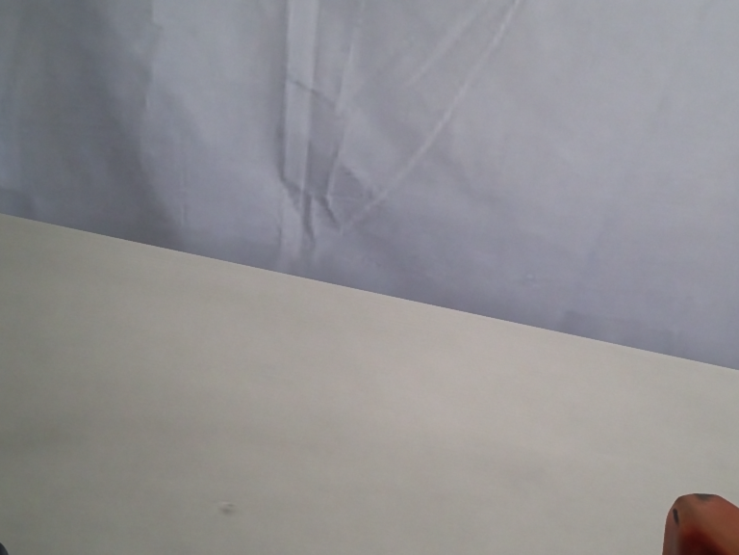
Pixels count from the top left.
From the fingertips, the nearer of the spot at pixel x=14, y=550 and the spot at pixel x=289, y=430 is the spot at pixel x=14, y=550.
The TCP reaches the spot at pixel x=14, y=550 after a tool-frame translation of 0.146 metres left, 0.173 metres down and 0.267 metres forward.
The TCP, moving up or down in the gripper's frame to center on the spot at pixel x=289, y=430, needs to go 0.181 metres down.
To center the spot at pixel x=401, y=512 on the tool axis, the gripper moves 0.030 metres right and 0.211 metres down.
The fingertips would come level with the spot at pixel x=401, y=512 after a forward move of 0.342 metres.
